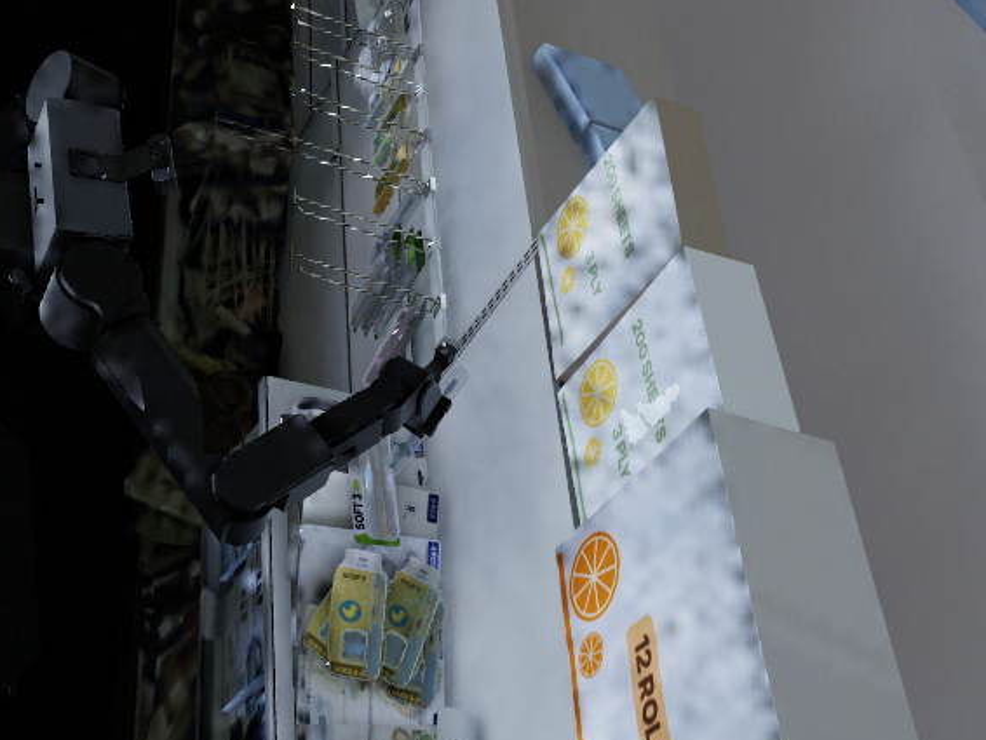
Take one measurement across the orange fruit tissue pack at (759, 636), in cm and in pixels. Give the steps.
Real size: about 39.1 cm
Edges: (568, 660), (884, 621)
Size in pixels = sqrt((884 - 568)^2 + (660 - 621)^2) = 318 px
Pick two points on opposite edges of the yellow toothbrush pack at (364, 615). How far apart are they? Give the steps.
Real size: about 8.1 cm
Edges: (329, 614), (384, 616)
Size in pixels = sqrt((384 - 329)^2 + (616 - 614)^2) = 55 px
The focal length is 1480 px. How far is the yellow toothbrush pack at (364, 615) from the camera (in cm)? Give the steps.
Depth = focal length * real size / size in pixels = 1480 * 8.1 / 55 = 218.0 cm
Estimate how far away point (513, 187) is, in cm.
244.8
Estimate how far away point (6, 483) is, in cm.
307.7
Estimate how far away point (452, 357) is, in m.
2.244
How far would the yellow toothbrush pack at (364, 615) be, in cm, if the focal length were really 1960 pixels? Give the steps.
Depth = focal length * real size / size in pixels = 1960 * 8.1 / 55 = 288.7 cm
